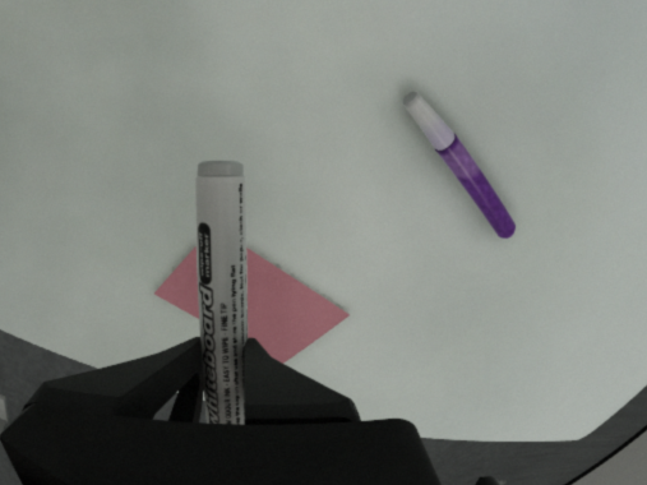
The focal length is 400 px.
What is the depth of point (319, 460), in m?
0.051
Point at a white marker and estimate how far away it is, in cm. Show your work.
Pixel: (222, 301)
Edge pixels: (198, 293), (247, 292)
Span in the image = sqrt((247 - 198)^2 + (293 - 292)^2) = 49 px
True span ≈ 1.6 cm
Depth = focal length * true span / span in the image = 400 * 1.6 / 49 = 13.1 cm
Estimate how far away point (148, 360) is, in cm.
9.2
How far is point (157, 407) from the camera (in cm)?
8.0
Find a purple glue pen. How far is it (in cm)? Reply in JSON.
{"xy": [468, 181], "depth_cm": 21.3}
